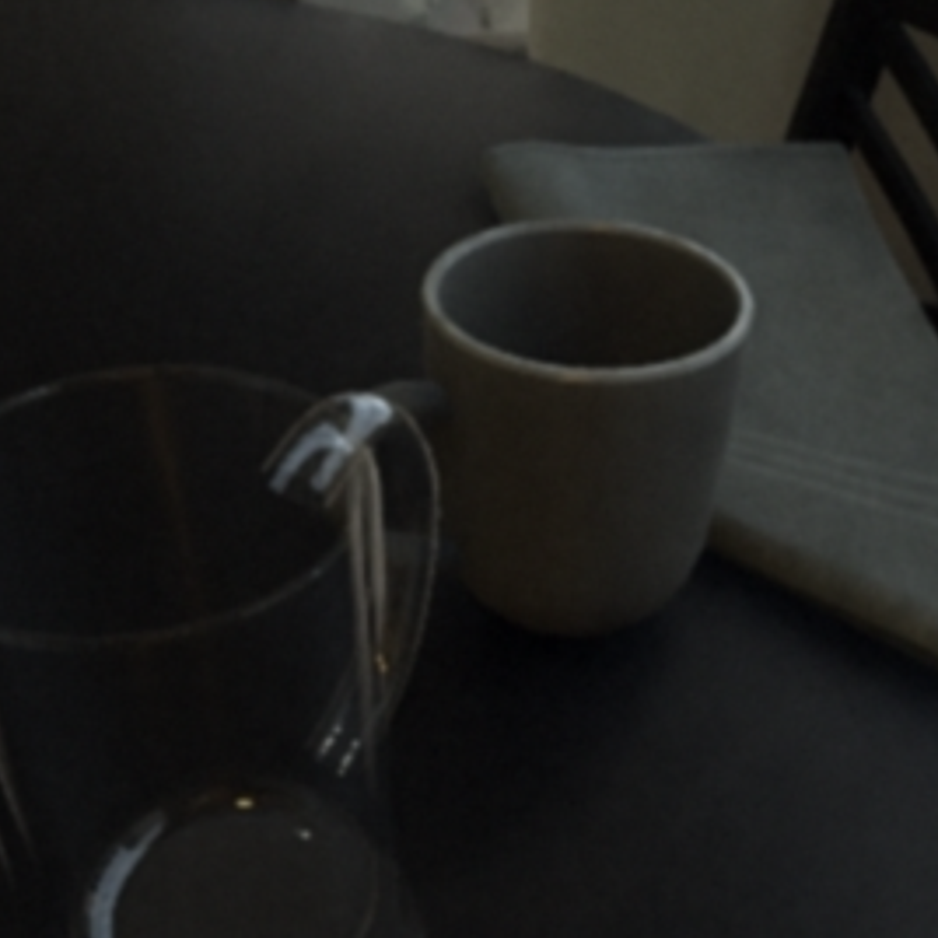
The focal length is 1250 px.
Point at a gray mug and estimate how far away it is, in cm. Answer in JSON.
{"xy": [621, 344], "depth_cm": 40.3}
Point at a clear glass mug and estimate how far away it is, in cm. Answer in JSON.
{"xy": [229, 880], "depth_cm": 22.8}
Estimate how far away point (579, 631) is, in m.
0.383
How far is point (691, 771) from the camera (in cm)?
36.2
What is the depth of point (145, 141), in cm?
67.9
